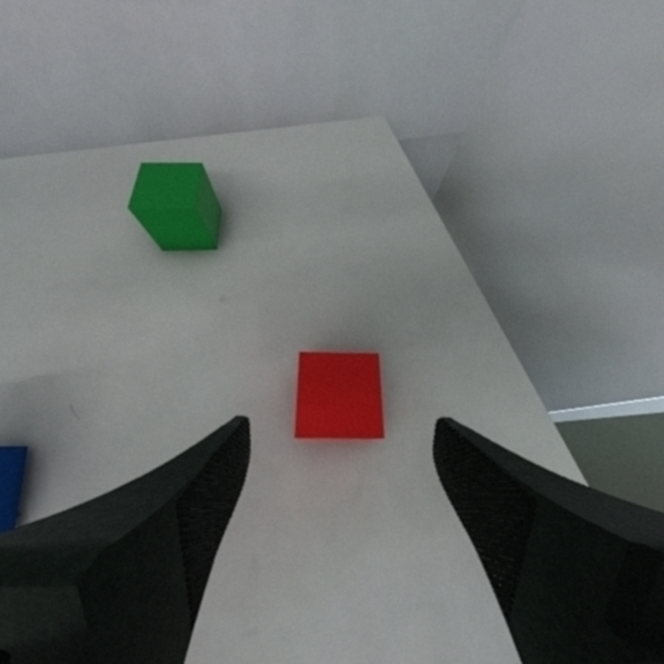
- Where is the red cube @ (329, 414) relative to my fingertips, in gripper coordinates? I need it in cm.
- Move 0.5 centimeters to the left, 1.0 centimeters down and 3.9 centimeters forward.
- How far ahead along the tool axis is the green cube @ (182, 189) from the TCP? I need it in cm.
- Close to 13.6 centimeters.
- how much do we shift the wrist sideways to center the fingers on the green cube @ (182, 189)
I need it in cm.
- Best guess: 11.6 centimeters to the left.
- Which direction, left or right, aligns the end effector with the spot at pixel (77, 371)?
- Easy: left.
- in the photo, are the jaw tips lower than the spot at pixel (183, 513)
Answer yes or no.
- No.
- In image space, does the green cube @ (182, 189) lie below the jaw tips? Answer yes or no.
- No.
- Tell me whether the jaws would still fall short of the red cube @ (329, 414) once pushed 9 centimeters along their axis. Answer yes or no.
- No.
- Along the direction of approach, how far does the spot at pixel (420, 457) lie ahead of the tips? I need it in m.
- Roughly 0.065 meters ahead of the tips.
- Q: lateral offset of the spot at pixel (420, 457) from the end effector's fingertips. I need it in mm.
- 59 millimeters to the right or so.
